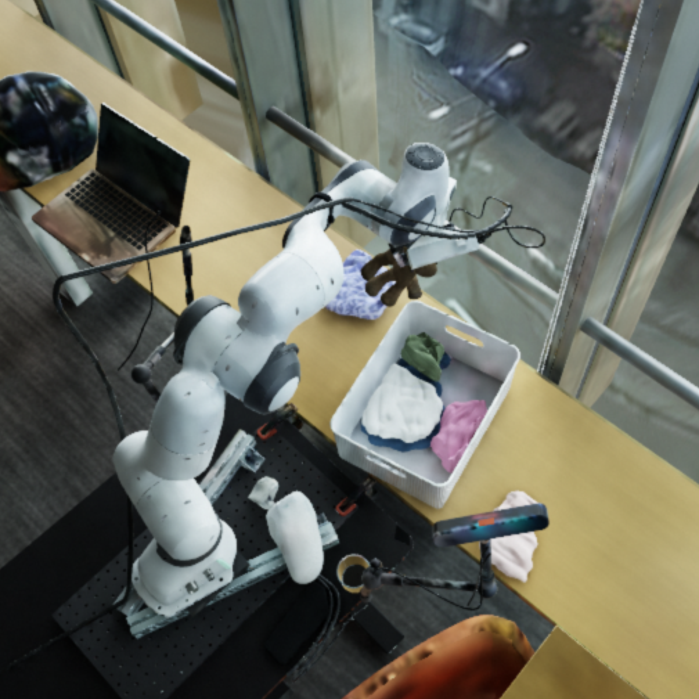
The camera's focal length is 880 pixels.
### The laptop at pixel 87,223 or the spot at 417,190: which one is farther away from the camera? Tell me briefly.
The laptop at pixel 87,223.

### Which is the far one, the brown plush animal at pixel 371,271 or the spot at 105,349? Tell me briefly.
The farther one is the spot at 105,349.

### What depth would a depth sensor at the camera report for the spot at 641,40? Tell me briefly.
Close to 4.2 feet.

### Is the dark green cloth at pixel 420,359 less than 4 feet away from where the picture was taken? True or false?
false

